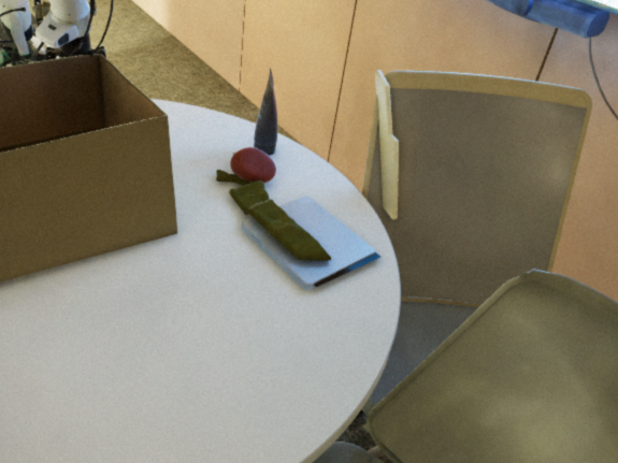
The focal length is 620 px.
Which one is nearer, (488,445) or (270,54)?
(488,445)

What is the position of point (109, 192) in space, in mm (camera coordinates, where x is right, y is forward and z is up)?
(-389, 1177, 76)

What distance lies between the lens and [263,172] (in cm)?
148.7

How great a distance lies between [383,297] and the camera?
1.248 meters

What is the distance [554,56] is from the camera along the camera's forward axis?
1.961 metres

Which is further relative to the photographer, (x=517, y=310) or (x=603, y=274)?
(x=603, y=274)

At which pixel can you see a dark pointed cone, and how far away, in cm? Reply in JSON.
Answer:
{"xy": [264, 115], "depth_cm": 156.2}

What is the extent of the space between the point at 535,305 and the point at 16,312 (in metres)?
0.899

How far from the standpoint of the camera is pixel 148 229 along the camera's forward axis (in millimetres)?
1272

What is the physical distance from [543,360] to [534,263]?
62.0 cm

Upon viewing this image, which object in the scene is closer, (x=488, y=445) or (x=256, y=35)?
(x=488, y=445)

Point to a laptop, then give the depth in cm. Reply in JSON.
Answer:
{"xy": [345, 260], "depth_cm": 129.9}

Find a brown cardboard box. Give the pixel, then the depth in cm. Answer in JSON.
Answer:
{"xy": [17, 139], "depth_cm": 136.7}

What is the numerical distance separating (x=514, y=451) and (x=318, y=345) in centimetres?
36.9

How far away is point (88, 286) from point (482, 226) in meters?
0.973

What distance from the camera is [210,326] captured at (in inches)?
44.00

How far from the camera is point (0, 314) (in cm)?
106.5

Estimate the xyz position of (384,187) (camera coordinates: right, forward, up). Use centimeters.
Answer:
(17.6, 155.5, 10.4)

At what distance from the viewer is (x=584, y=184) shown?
6.473ft

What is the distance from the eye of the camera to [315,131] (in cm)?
307.0
